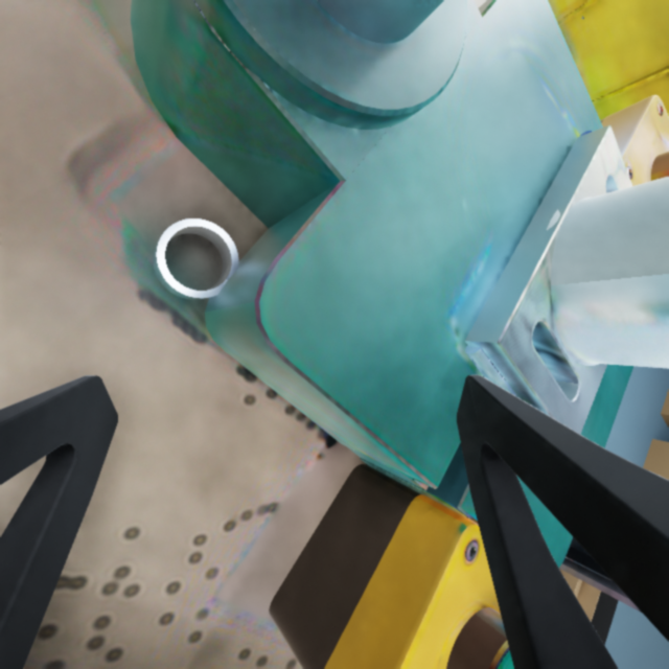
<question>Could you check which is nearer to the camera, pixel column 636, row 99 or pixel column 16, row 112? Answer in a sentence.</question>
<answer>Pixel column 16, row 112 is closer to the camera.</answer>
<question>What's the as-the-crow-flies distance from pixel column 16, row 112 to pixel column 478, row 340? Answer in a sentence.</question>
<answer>It comes to 139 mm.</answer>
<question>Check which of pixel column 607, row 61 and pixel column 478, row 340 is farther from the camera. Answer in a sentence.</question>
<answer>The farther one is pixel column 607, row 61.</answer>
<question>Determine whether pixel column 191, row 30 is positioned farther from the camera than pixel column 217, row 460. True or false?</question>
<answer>false</answer>
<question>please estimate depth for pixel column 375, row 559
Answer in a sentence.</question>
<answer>The depth is 124 mm.</answer>
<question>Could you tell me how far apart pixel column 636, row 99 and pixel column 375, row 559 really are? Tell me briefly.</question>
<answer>About 311 mm, straight-line.</answer>
